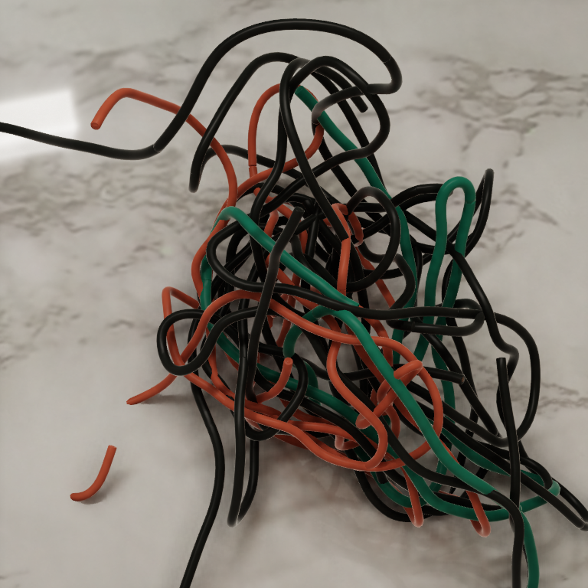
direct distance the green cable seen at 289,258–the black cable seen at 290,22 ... 2.7 inches
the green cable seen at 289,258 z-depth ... 17.2 inches
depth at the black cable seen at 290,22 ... 15.4 inches
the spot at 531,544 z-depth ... 18.2 inches
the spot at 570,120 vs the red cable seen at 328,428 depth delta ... 3.6 inches
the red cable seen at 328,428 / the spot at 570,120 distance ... 5.9 inches
